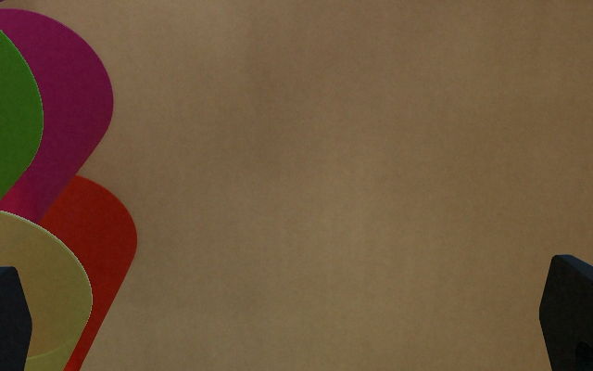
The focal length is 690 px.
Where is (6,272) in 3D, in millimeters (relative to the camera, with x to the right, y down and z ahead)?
(-46, 14, 109)

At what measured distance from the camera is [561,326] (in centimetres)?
11.2

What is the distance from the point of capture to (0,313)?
0.107m

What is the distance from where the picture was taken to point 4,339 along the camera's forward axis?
108 mm

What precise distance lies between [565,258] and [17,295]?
90 mm

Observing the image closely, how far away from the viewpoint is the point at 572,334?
0.108 metres

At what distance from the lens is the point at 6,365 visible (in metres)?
0.109

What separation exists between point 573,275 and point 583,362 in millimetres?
13

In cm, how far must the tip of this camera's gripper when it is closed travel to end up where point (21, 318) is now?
4.5

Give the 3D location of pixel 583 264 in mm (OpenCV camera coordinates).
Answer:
(45, 12, 108)

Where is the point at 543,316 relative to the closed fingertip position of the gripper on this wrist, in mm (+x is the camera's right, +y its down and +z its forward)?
(45, 5, 2)

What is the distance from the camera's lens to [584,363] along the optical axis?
107 millimetres

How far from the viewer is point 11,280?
0.111m

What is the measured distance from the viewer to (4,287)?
0.108 metres

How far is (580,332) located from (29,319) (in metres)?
0.090

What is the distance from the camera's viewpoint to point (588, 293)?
0.101 m

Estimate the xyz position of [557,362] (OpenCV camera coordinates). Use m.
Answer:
(0.043, 0.029, 0.114)

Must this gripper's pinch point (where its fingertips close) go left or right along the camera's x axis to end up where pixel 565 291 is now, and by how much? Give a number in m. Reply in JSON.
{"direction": "right", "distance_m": 0.045}
